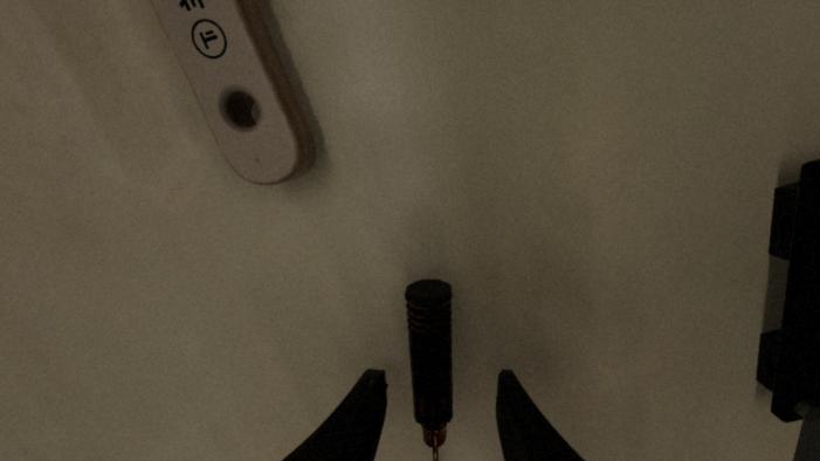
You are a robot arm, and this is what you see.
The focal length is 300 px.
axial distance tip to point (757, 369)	20 millimeters
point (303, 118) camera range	101 millimeters
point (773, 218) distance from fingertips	156 millimeters
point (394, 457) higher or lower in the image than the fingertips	lower
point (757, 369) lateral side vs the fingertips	right
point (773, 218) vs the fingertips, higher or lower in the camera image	higher
